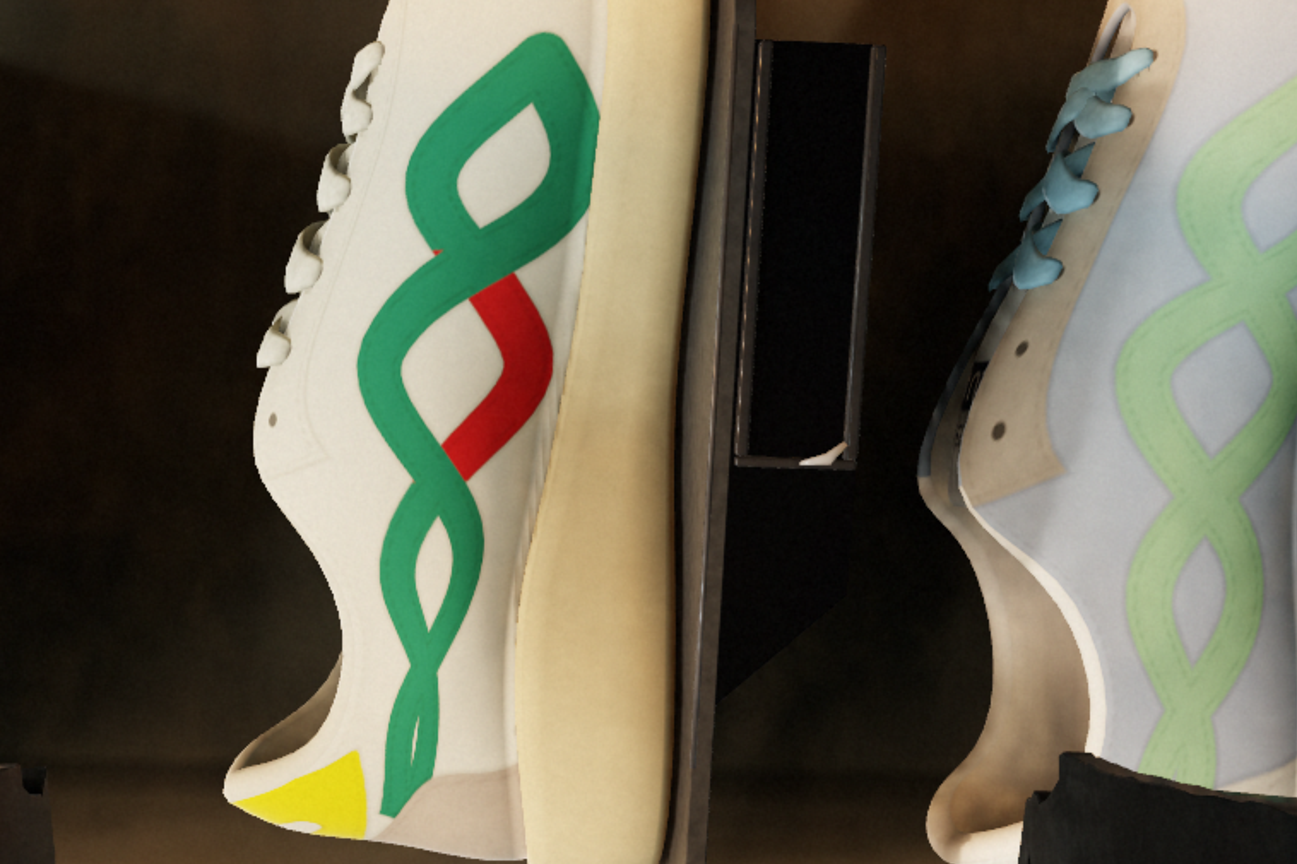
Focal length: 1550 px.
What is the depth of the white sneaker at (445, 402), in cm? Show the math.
True span ≈ 8.3 cm
Edge pixels: (261, 388), (675, 420)
Span in pixels = sqrt((675 - 261)^2 + (420 - 388)^2) = 415 px
Depth = focal length * true span / span in pixels = 1550 * 8.3 / 415 = 31.0 cm
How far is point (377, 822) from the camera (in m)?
0.313
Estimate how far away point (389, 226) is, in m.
0.297
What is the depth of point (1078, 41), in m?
0.419
